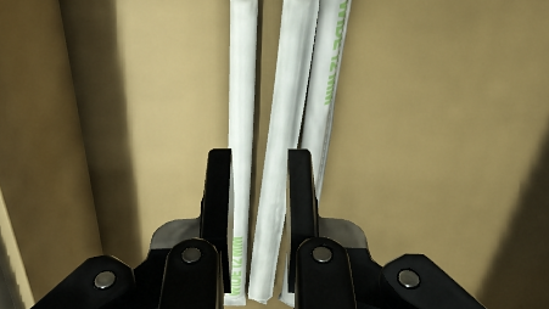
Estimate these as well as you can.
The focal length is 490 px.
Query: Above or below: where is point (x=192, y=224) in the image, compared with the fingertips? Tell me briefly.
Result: In the image, point (x=192, y=224) is below the fingertips.
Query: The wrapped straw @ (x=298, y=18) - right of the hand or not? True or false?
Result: True.
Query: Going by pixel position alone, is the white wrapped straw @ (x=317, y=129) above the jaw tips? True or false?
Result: True.
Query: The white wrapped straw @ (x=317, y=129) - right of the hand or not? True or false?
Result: True.
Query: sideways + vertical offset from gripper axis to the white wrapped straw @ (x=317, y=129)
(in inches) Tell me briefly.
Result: You'd move 1.2 inches to the right and 1.9 inches down.
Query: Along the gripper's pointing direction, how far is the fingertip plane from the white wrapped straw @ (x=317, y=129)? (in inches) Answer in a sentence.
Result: Ignoring sideways offset, the white wrapped straw @ (x=317, y=129) is ahead of the fingertips along the approach axis by 3.6 inches.
